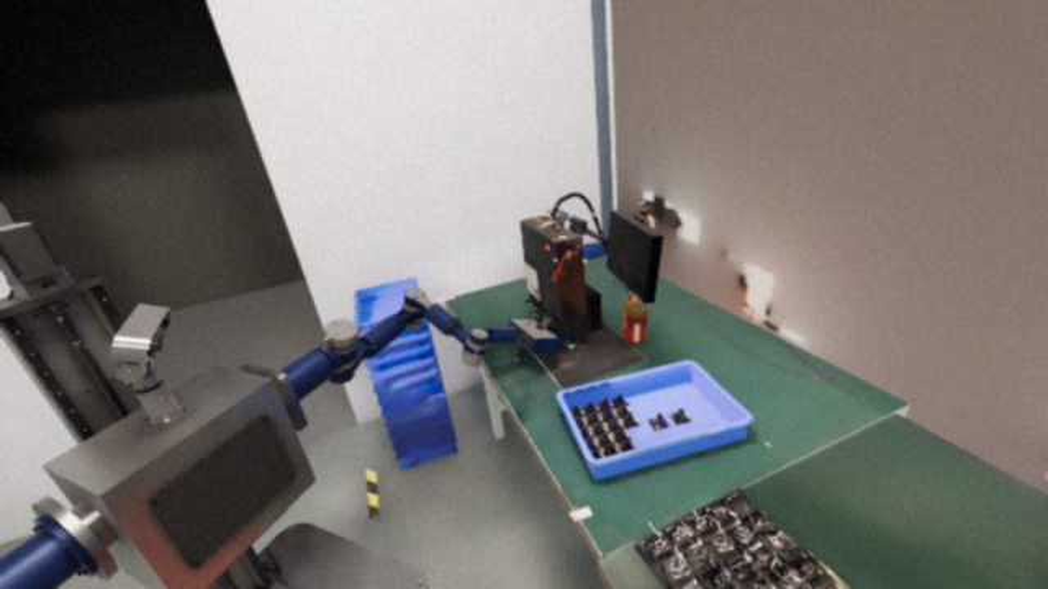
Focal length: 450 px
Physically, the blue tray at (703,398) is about 0.38 metres in length.
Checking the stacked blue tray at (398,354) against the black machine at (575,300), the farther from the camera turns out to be the stacked blue tray.
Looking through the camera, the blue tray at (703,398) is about 1.12 metres away.
